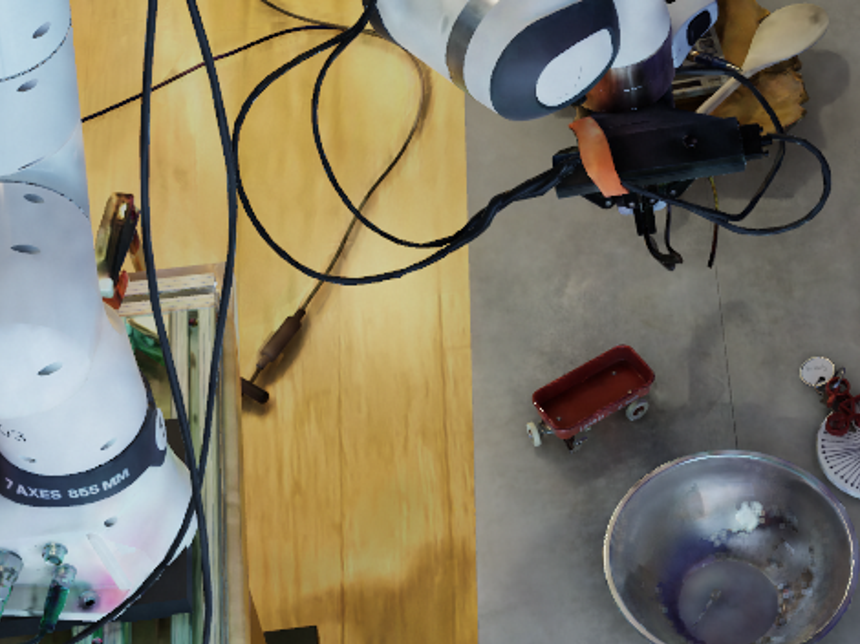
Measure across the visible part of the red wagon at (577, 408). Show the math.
Actual span ≈ 11.7 cm
Edges: (528, 435), (651, 369)
Span in the image = √((651 − 528)² + (435 − 369)²) = 140 px
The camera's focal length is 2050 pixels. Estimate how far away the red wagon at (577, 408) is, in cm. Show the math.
Depth = focal length × actual span / span in the image = 2050 × 11.7 / 140 = 171.3 cm
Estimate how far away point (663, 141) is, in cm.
150.5
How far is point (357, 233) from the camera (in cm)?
286.4
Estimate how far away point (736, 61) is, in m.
1.96
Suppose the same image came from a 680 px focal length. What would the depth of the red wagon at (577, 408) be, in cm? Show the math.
Depth = focal length × actual span / span in the image = 680 × 11.7 / 140 = 56.8 cm
